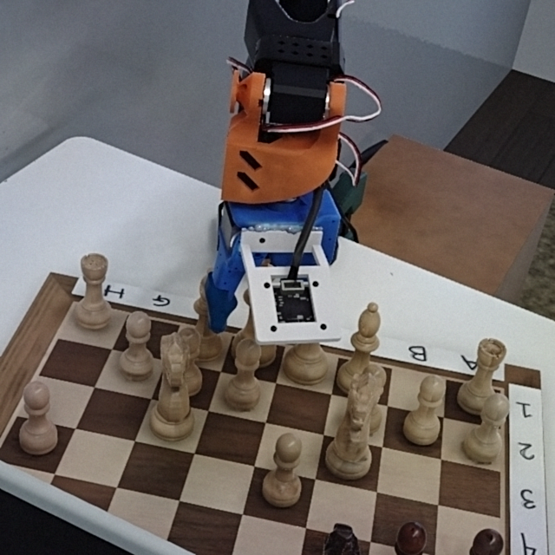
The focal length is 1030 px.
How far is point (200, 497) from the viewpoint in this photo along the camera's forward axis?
63.8cm

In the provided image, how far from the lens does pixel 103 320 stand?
2.439 feet

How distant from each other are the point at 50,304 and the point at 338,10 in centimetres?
30.3

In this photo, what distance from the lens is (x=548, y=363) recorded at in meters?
0.795

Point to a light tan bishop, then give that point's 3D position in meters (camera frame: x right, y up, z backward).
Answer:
(368,342), at (0.062, -0.044, -0.701)

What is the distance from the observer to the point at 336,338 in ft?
1.848

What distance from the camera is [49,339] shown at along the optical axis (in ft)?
2.410

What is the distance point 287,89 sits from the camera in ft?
1.850

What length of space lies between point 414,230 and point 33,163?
2.984 feet

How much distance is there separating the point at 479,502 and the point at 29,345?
1.066 ft

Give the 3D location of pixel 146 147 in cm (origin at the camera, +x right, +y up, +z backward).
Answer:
(-14.6, 14.4, -114.5)

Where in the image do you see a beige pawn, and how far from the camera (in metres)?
[244,388], 0.692 metres

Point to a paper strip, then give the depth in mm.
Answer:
[417,353], 765 mm

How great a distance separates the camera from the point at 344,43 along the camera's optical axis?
62.87 inches

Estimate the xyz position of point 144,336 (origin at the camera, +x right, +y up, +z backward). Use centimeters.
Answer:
(-8.9, -4.0, -69.2)

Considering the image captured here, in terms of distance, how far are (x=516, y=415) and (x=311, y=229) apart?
0.781 ft

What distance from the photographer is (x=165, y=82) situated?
1.128 metres

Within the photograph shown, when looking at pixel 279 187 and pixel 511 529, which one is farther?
pixel 511 529

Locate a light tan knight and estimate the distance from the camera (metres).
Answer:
(167, 413), 0.654 metres

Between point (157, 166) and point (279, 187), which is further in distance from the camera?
point (157, 166)

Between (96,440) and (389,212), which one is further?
(389,212)
